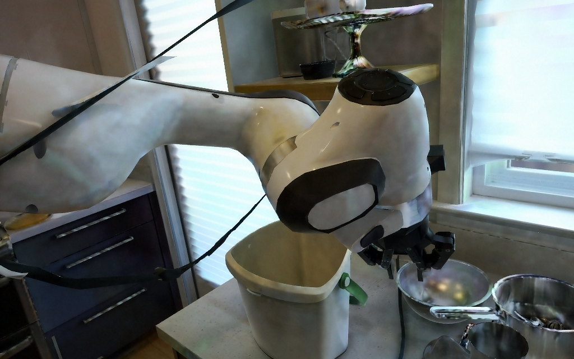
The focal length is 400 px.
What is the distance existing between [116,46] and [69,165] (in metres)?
1.991

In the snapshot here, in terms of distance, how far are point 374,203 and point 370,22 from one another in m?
0.565

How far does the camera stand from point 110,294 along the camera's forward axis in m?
2.054

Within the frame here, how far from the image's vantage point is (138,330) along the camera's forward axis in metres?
2.207

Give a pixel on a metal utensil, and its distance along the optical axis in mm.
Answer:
(534, 322), 819 mm

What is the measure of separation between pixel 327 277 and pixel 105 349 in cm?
171.7

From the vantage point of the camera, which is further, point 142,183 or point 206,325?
point 142,183

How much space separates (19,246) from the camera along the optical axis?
1.715m

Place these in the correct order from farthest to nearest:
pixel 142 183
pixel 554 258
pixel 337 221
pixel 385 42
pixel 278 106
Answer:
pixel 142 183 > pixel 385 42 > pixel 554 258 > pixel 278 106 > pixel 337 221

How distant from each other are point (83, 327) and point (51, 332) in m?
0.145

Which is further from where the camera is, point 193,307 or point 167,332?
point 193,307

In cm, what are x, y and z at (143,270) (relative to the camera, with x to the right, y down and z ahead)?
(-77.6, 49.1, 218.1)

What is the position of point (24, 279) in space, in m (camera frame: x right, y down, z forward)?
(-1.140, 0.432, 1.748)

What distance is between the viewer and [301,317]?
72.5 centimetres

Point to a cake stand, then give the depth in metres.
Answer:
[356, 60], 0.864 metres

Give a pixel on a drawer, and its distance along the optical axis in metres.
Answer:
(62, 235), 1.801 metres

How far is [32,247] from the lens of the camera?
5.752 ft

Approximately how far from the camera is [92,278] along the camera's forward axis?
24.7 cm

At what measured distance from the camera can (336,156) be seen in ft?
1.193

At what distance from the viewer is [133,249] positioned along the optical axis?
211.8 centimetres
